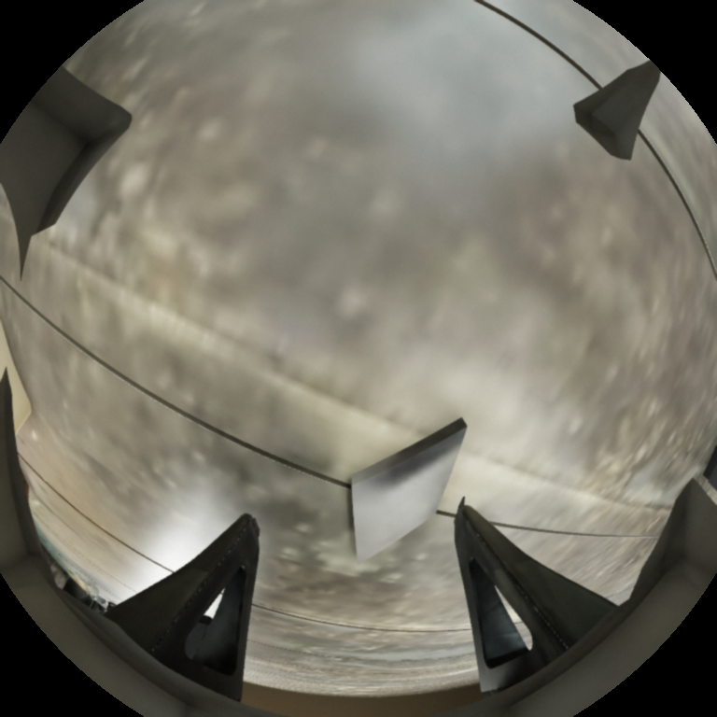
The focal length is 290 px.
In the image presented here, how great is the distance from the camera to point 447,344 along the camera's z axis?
0.268 feet

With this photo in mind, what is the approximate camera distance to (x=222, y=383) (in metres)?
0.087

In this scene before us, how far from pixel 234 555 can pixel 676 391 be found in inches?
8.73

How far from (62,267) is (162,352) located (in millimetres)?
69

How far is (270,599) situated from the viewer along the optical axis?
0.152m

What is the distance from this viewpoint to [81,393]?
0.091m

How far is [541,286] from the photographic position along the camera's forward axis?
7.5 centimetres

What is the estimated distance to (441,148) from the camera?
0.061m

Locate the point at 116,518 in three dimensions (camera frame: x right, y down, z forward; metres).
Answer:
(-0.170, 0.112, 0.128)

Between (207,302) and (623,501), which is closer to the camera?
(207,302)

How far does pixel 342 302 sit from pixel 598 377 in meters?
0.102

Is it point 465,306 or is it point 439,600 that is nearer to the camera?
point 465,306

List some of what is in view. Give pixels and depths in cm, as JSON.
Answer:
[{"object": "grey flat plate", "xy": [380, 518], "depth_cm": 10.1}]

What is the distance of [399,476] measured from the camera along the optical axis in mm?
92

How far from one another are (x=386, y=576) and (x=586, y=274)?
175 mm

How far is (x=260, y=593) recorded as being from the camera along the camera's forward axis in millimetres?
148

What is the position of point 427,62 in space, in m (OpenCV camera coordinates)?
(0.020, -0.086, 0.050)

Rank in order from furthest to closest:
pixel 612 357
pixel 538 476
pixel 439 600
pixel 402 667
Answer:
pixel 402 667, pixel 439 600, pixel 538 476, pixel 612 357
